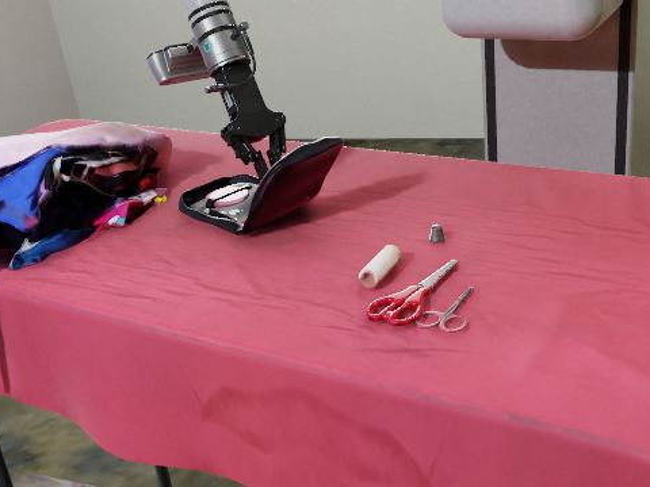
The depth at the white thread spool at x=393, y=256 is ninety-eight centimetres.
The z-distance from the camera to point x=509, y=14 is one hundred fourteen centimetres.
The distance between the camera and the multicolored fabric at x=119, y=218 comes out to one hundred sixteen centimetres.
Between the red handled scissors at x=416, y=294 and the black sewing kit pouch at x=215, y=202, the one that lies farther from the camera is the black sewing kit pouch.
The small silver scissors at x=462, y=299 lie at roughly ninety-one centimetres from the camera.
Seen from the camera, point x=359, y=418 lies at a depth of eighty-four centimetres.
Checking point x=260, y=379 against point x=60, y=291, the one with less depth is point x=260, y=379.
